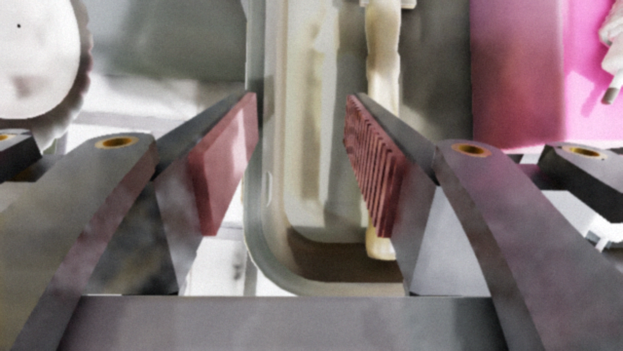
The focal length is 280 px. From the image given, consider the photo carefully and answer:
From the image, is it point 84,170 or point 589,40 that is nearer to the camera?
point 84,170

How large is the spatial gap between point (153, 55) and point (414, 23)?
0.63m

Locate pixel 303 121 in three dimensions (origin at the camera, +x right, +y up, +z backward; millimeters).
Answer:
(-6, 40, -207)

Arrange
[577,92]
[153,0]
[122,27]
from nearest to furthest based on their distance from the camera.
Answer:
1. [577,92]
2. [153,0]
3. [122,27]

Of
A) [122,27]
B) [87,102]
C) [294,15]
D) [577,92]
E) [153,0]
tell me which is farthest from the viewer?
[87,102]

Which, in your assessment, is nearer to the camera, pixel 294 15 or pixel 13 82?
pixel 13 82

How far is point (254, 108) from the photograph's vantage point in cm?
11.5

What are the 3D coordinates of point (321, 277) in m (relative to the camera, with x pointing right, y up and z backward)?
(0.006, -0.058, -0.160)

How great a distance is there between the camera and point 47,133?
0.18 m

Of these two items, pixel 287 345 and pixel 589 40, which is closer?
pixel 287 345

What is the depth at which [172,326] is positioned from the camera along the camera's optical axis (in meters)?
0.02

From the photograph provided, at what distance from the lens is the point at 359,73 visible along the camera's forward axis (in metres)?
0.21

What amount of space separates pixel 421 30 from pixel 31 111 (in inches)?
10.26

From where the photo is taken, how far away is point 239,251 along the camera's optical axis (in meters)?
0.81

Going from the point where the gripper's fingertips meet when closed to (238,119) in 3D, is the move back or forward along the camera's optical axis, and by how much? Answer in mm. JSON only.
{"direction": "back", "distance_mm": 35}

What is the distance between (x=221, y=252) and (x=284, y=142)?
68.9 cm

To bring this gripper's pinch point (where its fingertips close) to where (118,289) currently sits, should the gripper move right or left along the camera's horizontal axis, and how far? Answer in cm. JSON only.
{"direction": "left", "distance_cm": 3.1}

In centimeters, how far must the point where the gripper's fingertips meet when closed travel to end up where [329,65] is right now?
10.3

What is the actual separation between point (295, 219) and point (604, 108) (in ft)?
0.60

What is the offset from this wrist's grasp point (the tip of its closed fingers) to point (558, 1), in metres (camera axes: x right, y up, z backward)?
(0.127, 0.061, -0.016)

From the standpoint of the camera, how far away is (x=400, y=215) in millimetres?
61

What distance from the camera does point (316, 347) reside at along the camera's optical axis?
2.1 cm

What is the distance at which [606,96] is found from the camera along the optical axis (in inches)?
4.75

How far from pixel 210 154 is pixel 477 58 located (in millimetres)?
216

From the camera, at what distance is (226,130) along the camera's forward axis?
0.07 m

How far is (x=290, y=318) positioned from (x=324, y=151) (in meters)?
0.19

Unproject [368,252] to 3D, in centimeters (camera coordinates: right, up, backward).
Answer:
(3.6, -4.8, -17.7)
